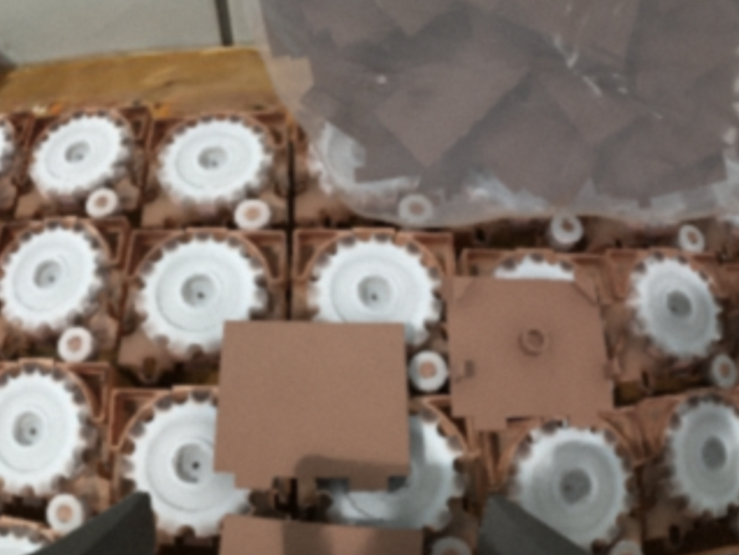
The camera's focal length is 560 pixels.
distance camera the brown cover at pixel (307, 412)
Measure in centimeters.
15.9 cm
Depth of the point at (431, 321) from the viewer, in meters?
0.189 m
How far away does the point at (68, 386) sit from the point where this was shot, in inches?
6.5 in
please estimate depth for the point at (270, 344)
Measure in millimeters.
168 mm
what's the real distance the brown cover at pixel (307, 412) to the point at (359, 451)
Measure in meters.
0.019 m
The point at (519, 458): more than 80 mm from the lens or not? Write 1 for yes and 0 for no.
1
